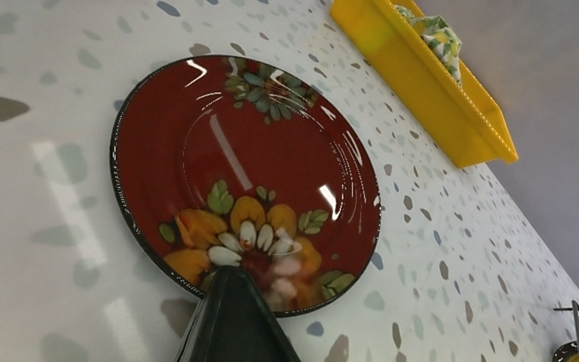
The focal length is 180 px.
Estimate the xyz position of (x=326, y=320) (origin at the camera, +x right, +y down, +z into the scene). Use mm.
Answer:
(22, 81, 105)

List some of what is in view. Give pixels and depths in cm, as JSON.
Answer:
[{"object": "dark red plate", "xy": [300, 197], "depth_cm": 12.0}, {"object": "yellow plastic tray", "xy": [411, 78], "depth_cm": 27.8}]

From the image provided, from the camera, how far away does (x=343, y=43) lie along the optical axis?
28.0 cm

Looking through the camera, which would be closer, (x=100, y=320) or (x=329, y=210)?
(x=100, y=320)

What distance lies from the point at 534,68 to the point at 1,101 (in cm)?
67.0

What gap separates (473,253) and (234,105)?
1.027ft

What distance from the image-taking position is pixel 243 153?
0.112 metres

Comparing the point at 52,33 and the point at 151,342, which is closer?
the point at 151,342

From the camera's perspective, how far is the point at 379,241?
15.1 centimetres

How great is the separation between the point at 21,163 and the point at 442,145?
1.409 ft

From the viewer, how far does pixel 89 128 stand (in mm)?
86

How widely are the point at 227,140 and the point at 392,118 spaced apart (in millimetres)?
248

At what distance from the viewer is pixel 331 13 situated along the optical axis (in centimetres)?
29.4

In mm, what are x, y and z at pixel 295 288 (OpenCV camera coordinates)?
(3, 52, 87)

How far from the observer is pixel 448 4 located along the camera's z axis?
389 mm

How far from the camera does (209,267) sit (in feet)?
0.242

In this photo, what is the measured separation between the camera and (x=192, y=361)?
0.134 ft

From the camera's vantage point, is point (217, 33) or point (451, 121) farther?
point (451, 121)
